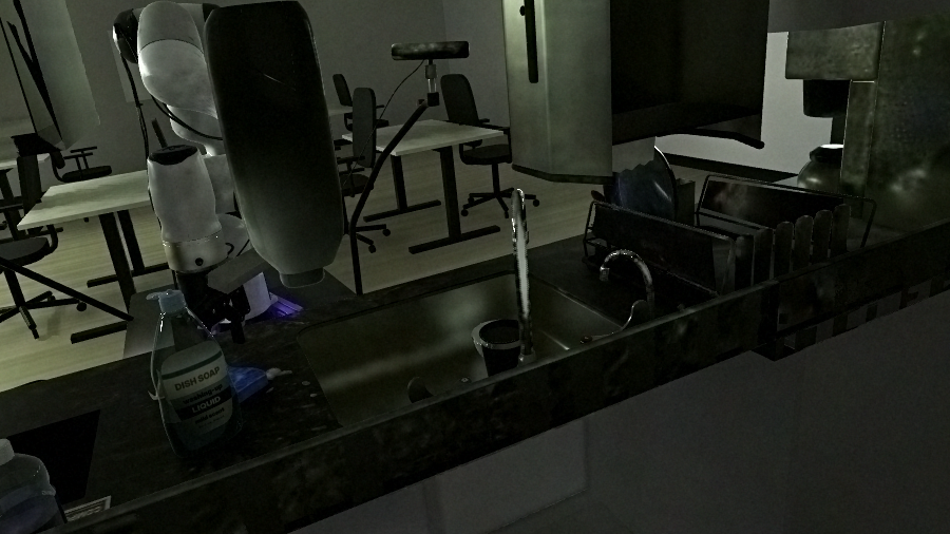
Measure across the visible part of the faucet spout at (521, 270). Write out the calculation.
Real size ≈ 23.6 cm
Edge pixels: (518, 189), (526, 355)
Size in pixels = √((526 - 518)² + (355 - 189)²) = 166 px
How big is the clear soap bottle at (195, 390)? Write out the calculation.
Real size ≈ 23.8 cm
Edge pixels: (170, 289), (210, 449)
Size in pixels = √((210 - 170)² + (449 - 289)²) = 165 px
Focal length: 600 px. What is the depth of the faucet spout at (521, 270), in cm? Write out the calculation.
Depth = focal length · real size / size in pixels = 600 · 23.6 / 166 = 85.3 cm
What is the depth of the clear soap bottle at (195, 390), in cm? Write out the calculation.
Depth = focal length · real size / size in pixels = 600 · 23.8 / 165 = 86.5 cm
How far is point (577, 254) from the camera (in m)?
1.398
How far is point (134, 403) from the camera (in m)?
0.999
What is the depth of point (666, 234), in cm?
107.3
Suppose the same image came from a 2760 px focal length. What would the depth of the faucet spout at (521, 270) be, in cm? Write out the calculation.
Depth = focal length · real size / size in pixels = 2760 · 23.6 / 166 = 392.4 cm
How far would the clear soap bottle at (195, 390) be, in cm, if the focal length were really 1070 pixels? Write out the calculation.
Depth = focal length · real size / size in pixels = 1070 · 23.8 / 165 = 154.3 cm
